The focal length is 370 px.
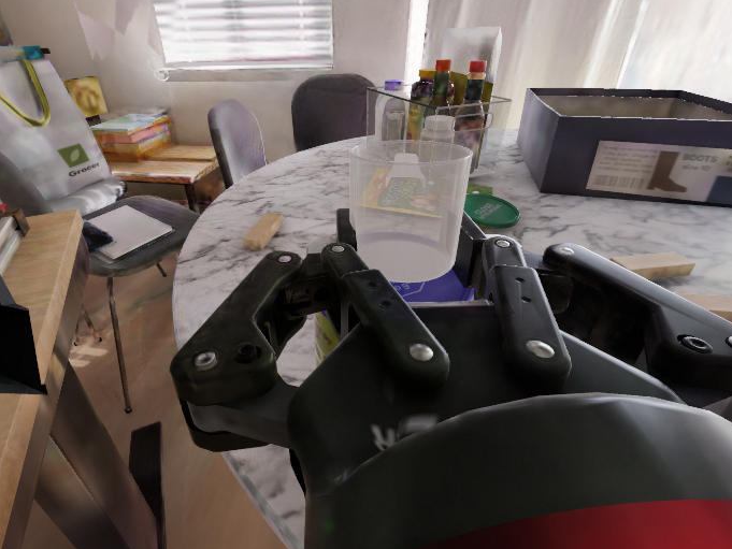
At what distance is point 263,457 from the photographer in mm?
238

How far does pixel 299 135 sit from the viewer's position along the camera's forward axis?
5.588ft

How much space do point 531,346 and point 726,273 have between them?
1.613ft

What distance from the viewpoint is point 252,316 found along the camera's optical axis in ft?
0.31

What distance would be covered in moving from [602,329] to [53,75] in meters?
1.67

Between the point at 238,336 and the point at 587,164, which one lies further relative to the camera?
the point at 587,164

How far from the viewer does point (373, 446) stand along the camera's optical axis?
7.0cm

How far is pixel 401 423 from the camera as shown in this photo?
74 mm

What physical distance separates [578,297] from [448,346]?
7.1 cm

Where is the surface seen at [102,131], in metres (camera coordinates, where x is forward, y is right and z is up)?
(1.549, -1.237, 0.671)

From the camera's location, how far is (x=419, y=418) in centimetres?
7.5

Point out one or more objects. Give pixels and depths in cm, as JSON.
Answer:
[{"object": "measuring cup", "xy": [415, 179], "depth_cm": 12.4}, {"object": "dark open box", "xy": [651, 129], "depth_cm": 54.0}, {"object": "thin rectangular slab", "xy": [137, 229], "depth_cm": 103.8}, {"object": "wooden block", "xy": [255, 240], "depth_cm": 43.5}]

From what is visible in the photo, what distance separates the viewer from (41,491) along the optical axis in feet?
1.41

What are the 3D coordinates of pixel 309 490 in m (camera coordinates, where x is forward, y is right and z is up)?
(0.066, -0.011, -0.037)

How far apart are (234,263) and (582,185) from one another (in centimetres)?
52.7

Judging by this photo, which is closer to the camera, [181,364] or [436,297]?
[181,364]

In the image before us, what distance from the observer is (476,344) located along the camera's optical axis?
3.72 inches

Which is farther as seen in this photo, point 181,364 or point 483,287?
point 483,287
